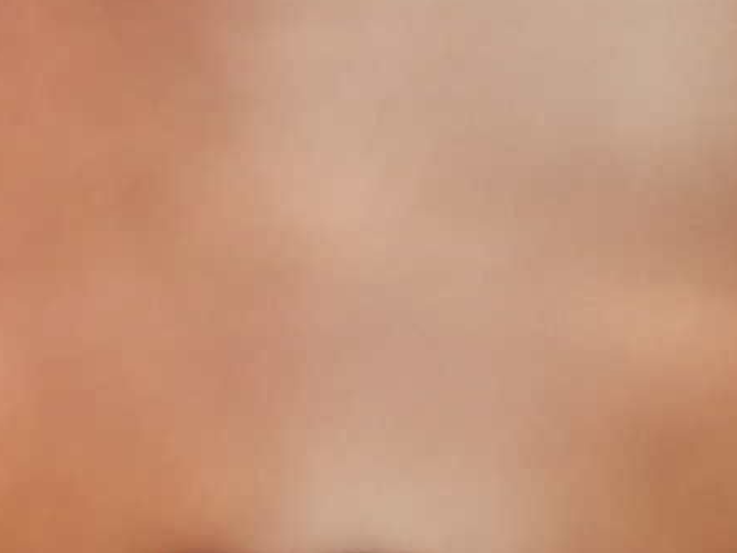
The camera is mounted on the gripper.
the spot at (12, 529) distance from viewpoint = 145 mm.
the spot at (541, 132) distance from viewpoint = 145 mm.
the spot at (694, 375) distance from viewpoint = 155 mm.
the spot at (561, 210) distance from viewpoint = 147 mm.
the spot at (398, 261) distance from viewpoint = 146 mm.
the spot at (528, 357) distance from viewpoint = 151 mm.
